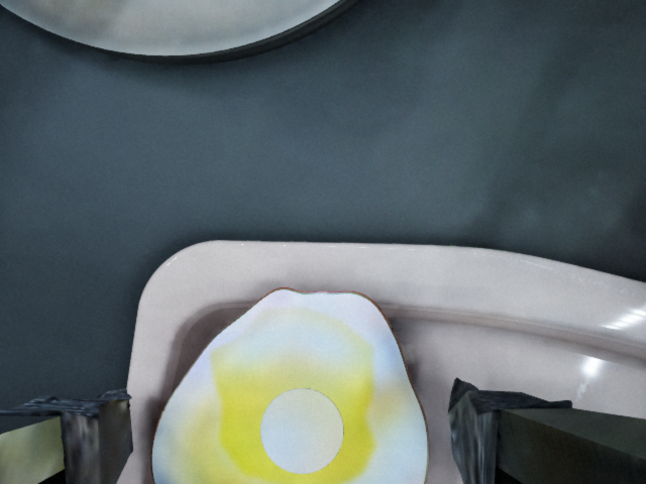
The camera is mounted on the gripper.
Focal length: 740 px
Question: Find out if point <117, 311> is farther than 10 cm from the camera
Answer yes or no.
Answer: Yes.

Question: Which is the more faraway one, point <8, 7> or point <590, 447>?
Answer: Point <8, 7>.

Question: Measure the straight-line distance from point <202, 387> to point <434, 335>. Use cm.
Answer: 5.3 cm.

